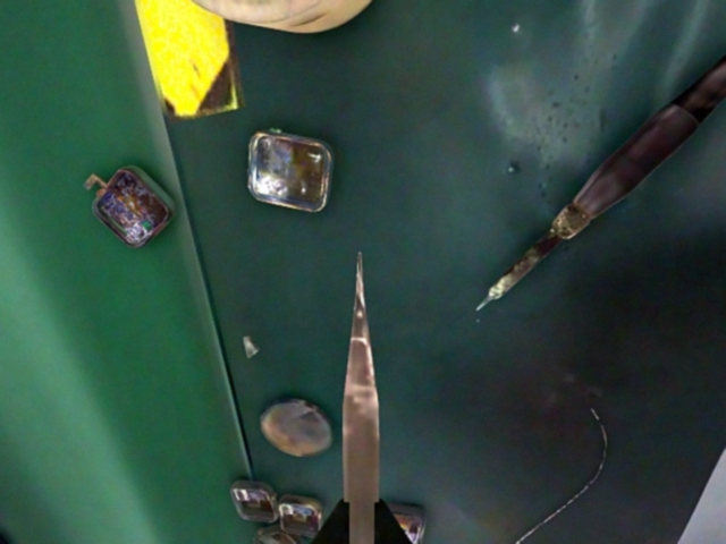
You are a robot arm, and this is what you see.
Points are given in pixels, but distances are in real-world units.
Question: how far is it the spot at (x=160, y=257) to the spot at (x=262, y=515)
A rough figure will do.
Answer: approx. 25 cm

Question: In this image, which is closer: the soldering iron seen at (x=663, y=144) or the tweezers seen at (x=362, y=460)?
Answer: the tweezers

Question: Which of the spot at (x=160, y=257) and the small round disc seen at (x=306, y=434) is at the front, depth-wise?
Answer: the spot at (x=160, y=257)

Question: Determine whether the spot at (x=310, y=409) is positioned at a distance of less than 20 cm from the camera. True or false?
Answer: false

